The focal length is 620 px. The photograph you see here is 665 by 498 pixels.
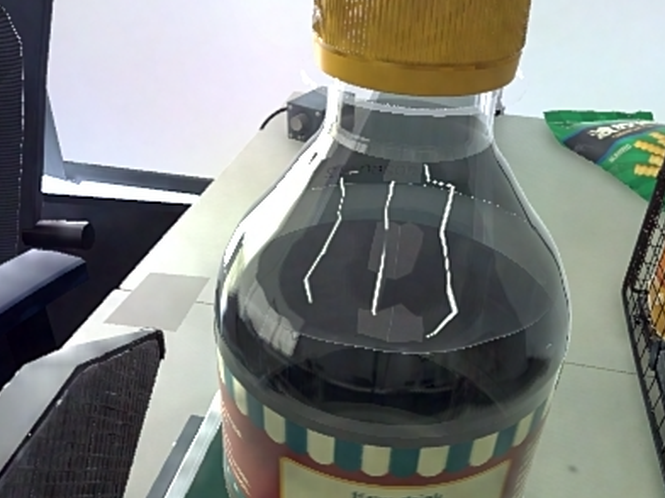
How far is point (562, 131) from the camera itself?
0.61 metres

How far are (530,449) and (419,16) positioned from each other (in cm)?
7.0

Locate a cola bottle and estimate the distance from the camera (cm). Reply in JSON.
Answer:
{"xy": [438, 410], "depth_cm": 8.4}

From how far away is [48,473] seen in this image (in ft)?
0.23

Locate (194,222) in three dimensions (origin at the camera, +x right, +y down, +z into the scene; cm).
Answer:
(-10.3, -2.0, 46.7)

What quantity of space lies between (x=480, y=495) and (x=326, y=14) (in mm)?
75

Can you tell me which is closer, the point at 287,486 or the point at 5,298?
the point at 287,486

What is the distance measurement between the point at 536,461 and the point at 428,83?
0.26 m

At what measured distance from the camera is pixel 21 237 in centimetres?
71.9

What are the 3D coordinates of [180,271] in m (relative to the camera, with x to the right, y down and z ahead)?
(-0.100, 0.015, 0.413)

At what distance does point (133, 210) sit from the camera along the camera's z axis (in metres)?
1.13

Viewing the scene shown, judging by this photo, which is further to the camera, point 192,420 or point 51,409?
point 192,420

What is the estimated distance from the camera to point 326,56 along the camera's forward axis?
0.08 meters

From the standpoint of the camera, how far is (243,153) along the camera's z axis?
1.886 feet

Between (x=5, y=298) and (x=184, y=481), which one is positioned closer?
(x=184, y=481)

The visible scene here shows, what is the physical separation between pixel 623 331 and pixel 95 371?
35.7 cm

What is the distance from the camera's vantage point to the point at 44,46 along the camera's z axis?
0.65 meters

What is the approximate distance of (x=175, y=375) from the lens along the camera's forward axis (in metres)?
0.33
